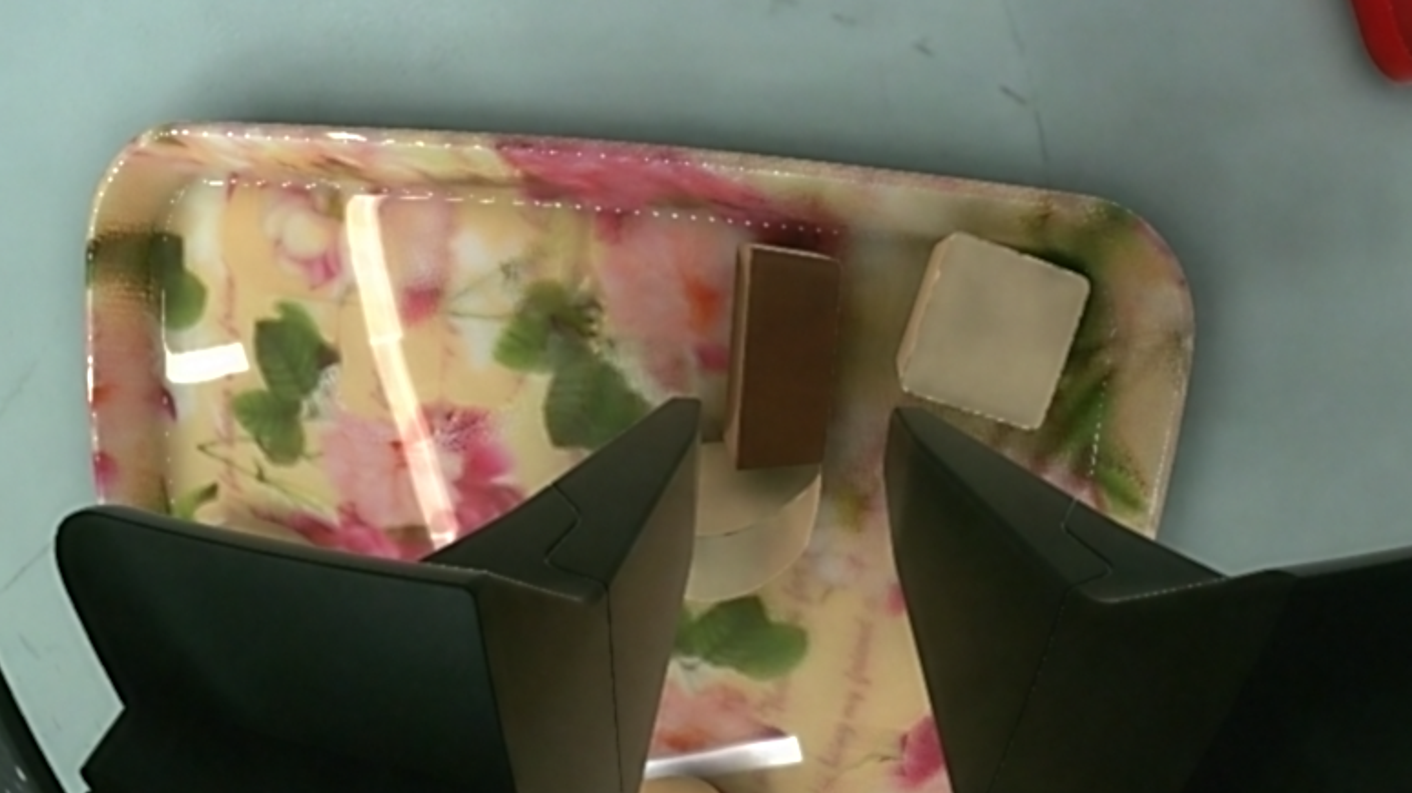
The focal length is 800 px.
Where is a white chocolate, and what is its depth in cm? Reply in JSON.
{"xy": [1018, 310], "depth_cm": 12.8}
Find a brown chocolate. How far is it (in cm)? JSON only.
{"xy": [794, 389], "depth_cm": 12.2}
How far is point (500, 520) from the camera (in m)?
0.06
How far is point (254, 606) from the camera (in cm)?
3.3
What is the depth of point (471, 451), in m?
0.14
